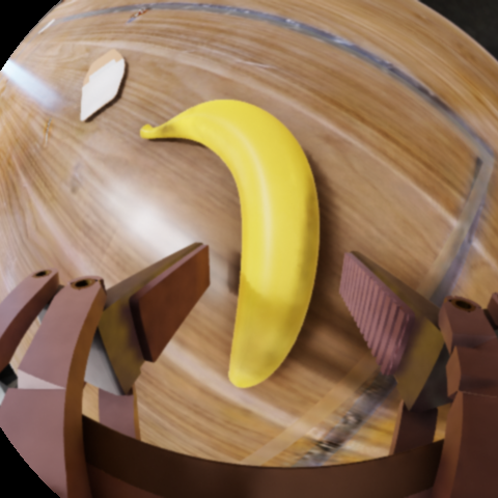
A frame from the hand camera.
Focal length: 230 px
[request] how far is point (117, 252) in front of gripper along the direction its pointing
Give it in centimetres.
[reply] Something like 1.5 cm.
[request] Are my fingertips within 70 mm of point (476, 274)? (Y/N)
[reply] N
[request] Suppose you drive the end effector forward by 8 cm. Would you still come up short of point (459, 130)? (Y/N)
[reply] N
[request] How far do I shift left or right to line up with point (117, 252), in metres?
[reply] That's 0.102 m left.
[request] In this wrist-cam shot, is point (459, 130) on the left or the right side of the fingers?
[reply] Right, that's it.
